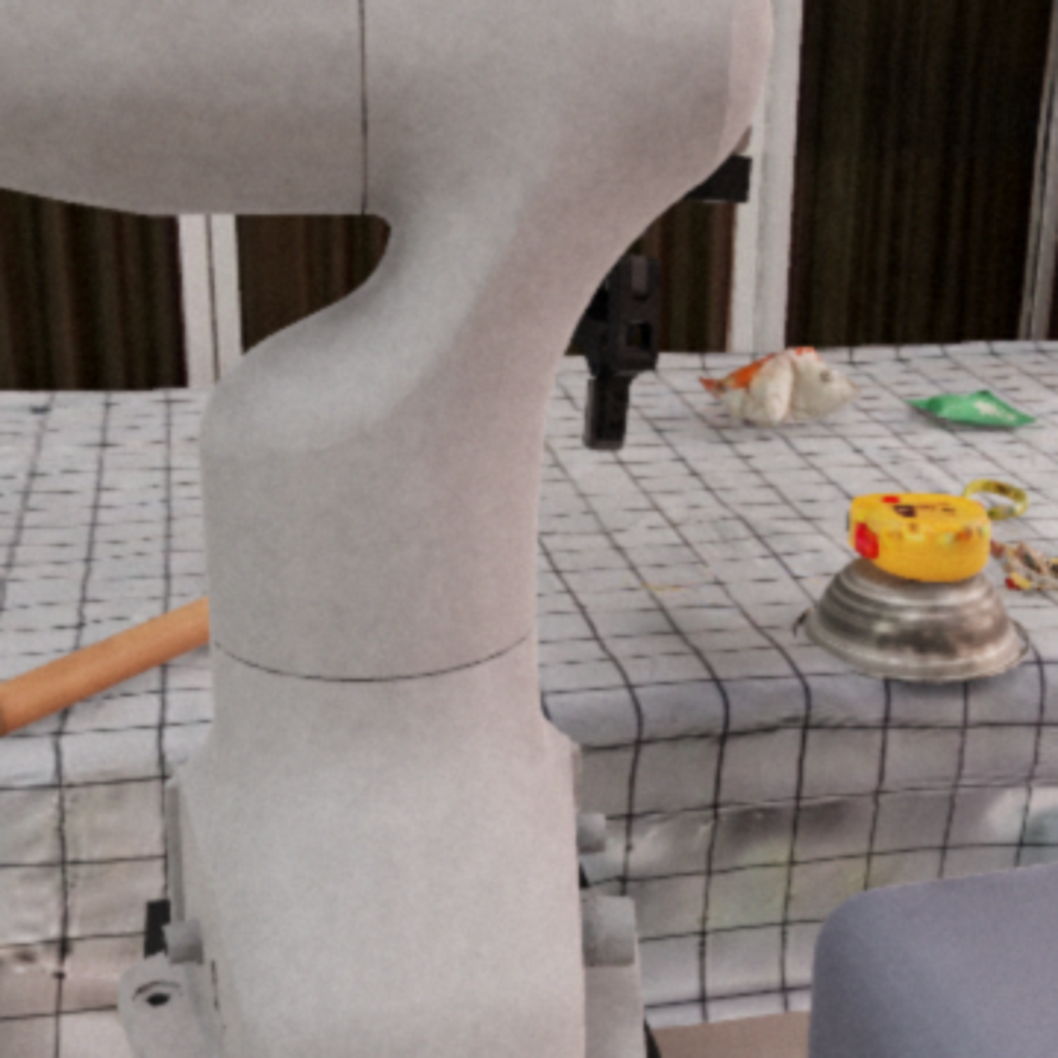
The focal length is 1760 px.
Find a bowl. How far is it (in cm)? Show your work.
Location: (865, 598)
Edges: (906, 681), (919, 582)
Span in the image = sqrt((919 - 906)^2 + (681 - 582)^2) = 100 px
True span: about 5.5 cm
Depth = focal length * true span / span in the image = 1760 * 5.5 / 100 = 96.8 cm
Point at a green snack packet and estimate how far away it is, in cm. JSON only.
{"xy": [944, 404], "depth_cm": 145.9}
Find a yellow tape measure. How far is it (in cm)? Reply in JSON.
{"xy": [933, 533], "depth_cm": 94.9}
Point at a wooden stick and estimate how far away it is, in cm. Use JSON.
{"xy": [57, 692], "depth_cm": 87.0}
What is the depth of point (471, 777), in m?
0.560
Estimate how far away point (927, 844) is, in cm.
98.5
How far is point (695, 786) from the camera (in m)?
0.929
